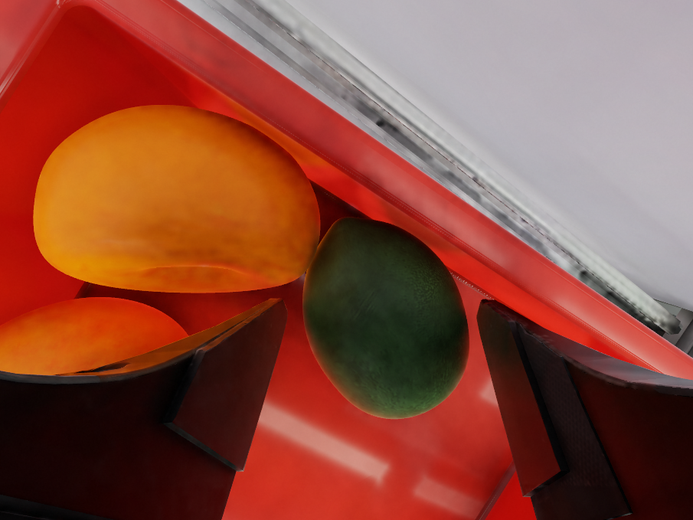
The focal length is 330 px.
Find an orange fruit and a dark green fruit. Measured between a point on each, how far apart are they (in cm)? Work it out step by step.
Orange fruit: pixel (122, 220), depth ≈ 8.1 cm
Dark green fruit: pixel (398, 299), depth ≈ 11.4 cm
Offset across the image ≈ 7.3 cm
Depth offset = 11.4 − 8.1 = 3.3 cm
Total distance = √(offset across the image² + depth offset²) = √(7.3² + 3.3²) = 8.0 cm
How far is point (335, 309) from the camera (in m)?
0.116
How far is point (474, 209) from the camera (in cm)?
10.6
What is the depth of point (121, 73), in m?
0.108
